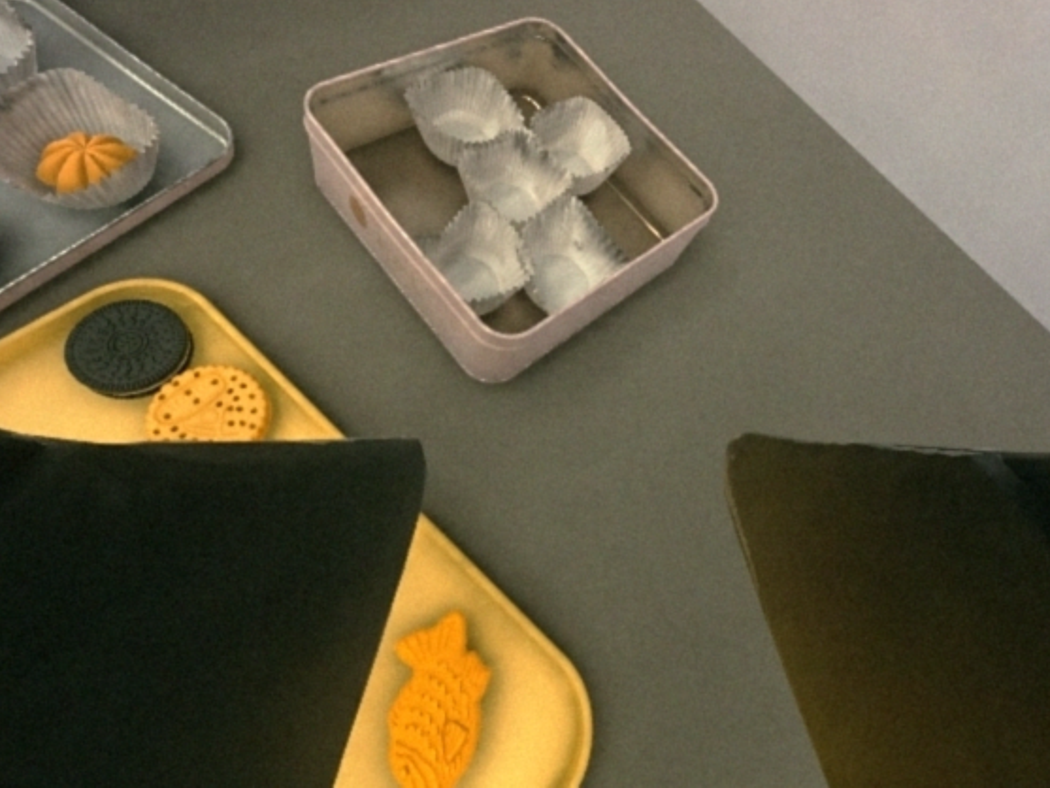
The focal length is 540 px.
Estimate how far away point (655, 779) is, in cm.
24.1
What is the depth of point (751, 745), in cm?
25.8
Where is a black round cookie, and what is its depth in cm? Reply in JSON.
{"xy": [104, 357], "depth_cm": 24.0}
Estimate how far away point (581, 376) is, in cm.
31.8
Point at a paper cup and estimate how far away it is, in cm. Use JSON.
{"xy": [95, 106], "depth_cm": 28.7}
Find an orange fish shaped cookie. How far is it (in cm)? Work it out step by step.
Position in the image: (421, 713)
Edge pixels: (398, 695), (478, 702)
Size in the image = sqrt((478 - 398)^2 + (702 - 695)^2) = 80 px
True size ≈ 3.3 cm
Distance = focal length * true size / size in the image = 540 * 3.3 / 80 = 22.3 cm
